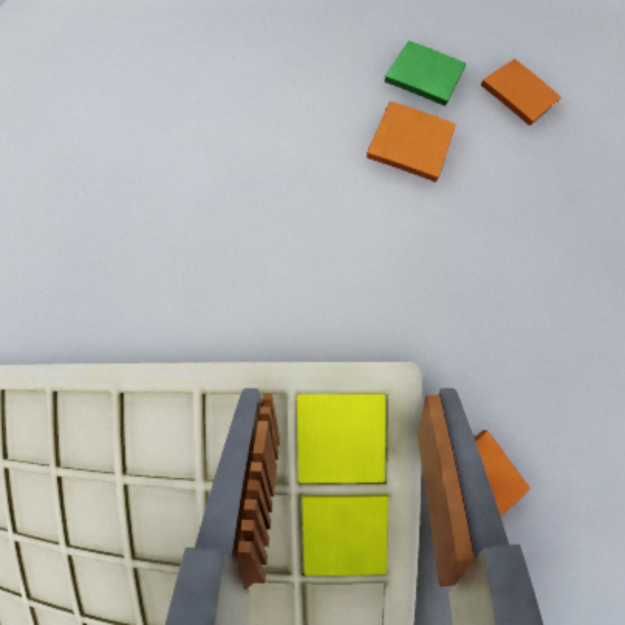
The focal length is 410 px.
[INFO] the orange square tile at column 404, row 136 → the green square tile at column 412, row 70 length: 3.4 centimeters
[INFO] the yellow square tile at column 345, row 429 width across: 2.5 centimeters
